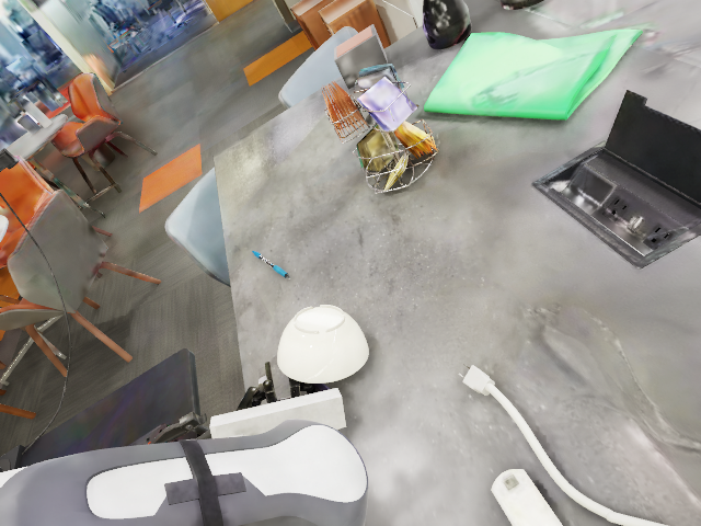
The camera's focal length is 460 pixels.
width of the white bowl at pixel <315, 336> = 12.2 centimeters
estimated depth of the green folded cloth at pixel <550, 81> = 84.5 centimeters
camera-to-black jug at pixel <452, 15> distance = 110.3 centimeters
the black jug at pixel <452, 15> ↔ the white power strip at pixel <538, 512> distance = 106.1 centimeters
closer to viewer the white power strip at pixel <538, 512> vs the white bowl at pixel <315, 336> = the white power strip
